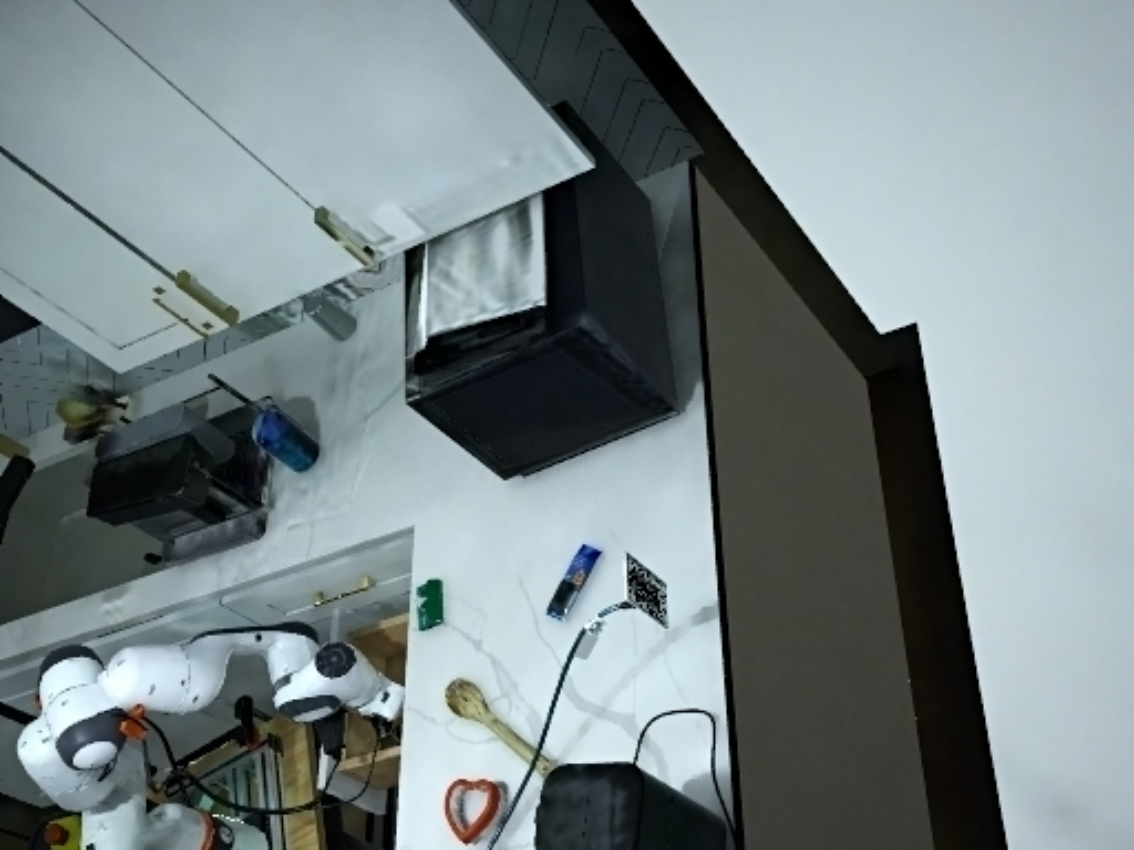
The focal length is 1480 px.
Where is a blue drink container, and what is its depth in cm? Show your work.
Location: (269, 426)
Endpoints: (256, 418), (314, 464)
Size in the image = sqrt((314 - 256)**2 + (464 - 418)**2) = 74 px
True size ~ 15.3 cm
Depth = focal length * true size / size in the image = 1480 * 15.3 / 74 = 306.0 cm
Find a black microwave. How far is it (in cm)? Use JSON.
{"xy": [599, 357], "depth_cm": 246.6}
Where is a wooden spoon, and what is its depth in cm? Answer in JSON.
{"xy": [523, 749], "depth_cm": 245.1}
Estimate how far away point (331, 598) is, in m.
3.098
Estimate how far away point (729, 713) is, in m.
2.293
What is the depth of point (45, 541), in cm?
387.3
